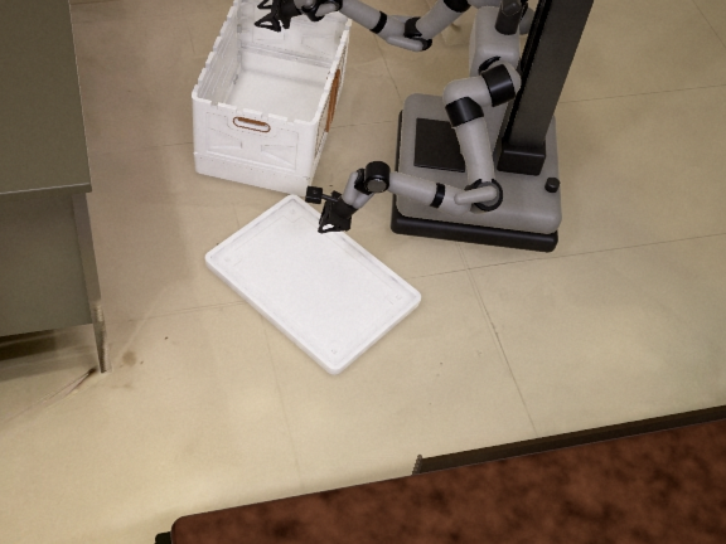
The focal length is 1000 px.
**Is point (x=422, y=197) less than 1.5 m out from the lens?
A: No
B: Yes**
A: No

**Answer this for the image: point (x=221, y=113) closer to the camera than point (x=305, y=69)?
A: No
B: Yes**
B: Yes

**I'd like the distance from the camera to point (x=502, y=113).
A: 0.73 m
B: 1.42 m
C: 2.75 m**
C: 2.75 m

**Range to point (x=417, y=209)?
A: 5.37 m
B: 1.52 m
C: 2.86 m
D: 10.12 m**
C: 2.86 m

